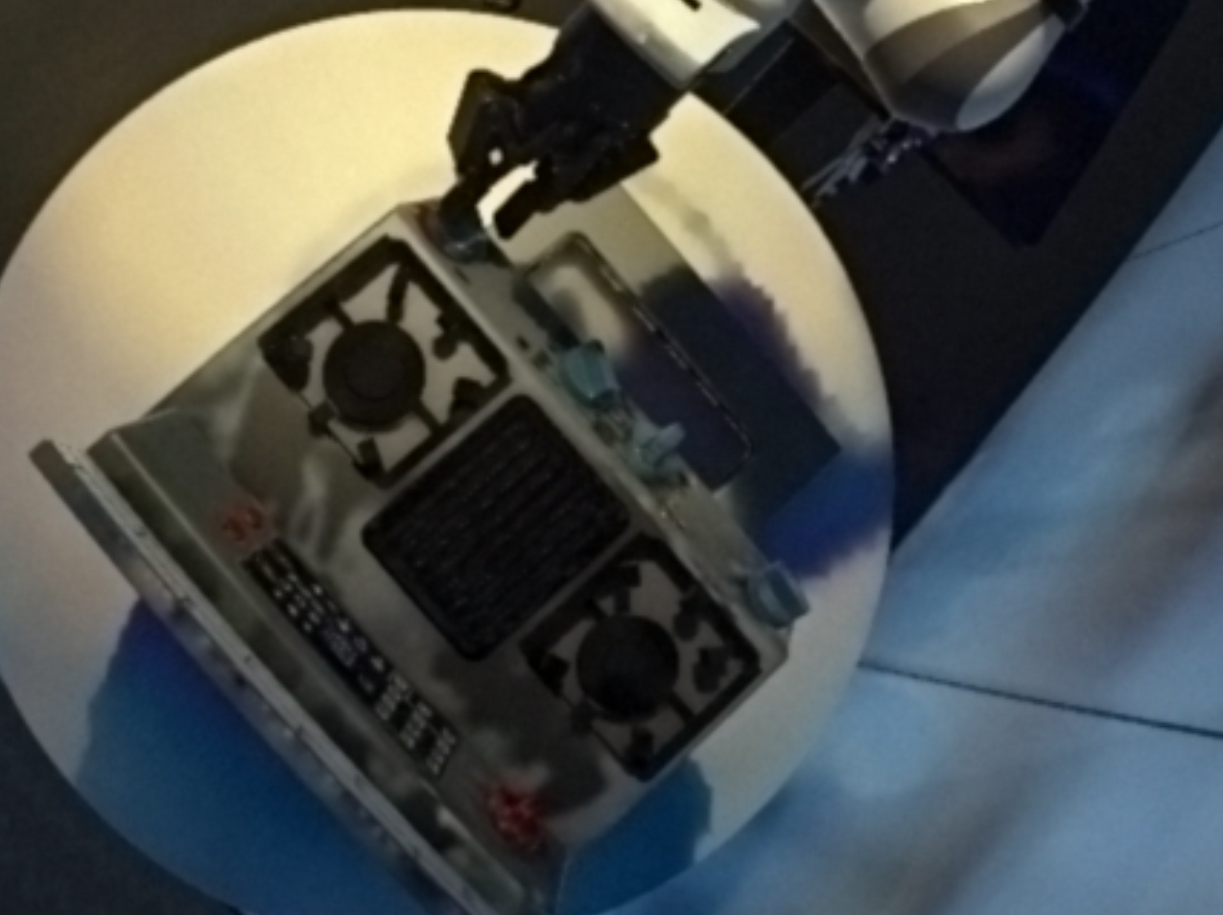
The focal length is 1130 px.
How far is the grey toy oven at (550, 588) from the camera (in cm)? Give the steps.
Actual size ≈ 36.5 cm
Endpoints: (292, 287), (690, 752)
Apparent size = √((690 − 292)² + (752 − 287)²) = 612 px
Depth = focal length × actual size ÷ apparent size = 1130 × 36.5 ÷ 612 = 67.4 cm
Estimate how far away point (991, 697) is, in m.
1.459
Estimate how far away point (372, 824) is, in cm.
48.1
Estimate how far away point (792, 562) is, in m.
1.069
